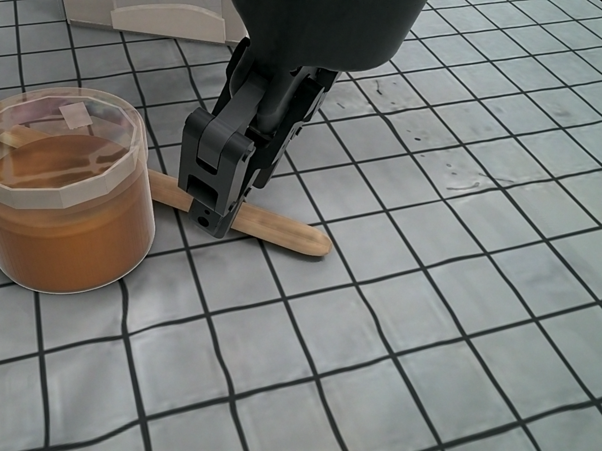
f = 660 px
measured depth of the point at column 320, row 202: 38.5 cm
range to the point at column 581, row 20: 58.3 cm
measured depth of the wooden stick at column 292, row 230: 34.4 cm
the point at column 7, row 90 z-depth: 45.6 cm
